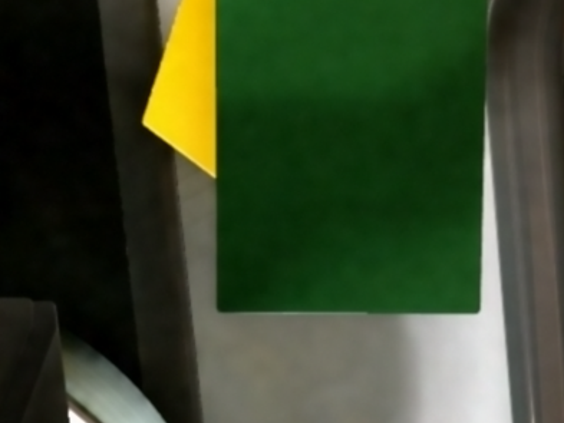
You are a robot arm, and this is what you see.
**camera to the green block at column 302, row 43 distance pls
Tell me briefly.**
The distance from the camera to the green block at column 302, row 43 is 103 millimetres.

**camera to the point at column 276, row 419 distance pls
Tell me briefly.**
The distance from the camera to the point at column 276, row 419 is 185 millimetres.

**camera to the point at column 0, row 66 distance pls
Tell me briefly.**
The distance from the camera to the point at column 0, row 66 is 175 millimetres.

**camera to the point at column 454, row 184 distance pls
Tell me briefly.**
The distance from the camera to the point at column 454, row 184 is 104 millimetres.

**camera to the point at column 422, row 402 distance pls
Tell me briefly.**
The distance from the camera to the point at column 422, row 402 is 184 millimetres.

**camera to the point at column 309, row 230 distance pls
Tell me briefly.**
The distance from the camera to the point at column 309, row 230 is 104 millimetres.

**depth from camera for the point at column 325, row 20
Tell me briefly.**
The estimated depth of the point at column 325, row 20 from the camera is 102 millimetres.

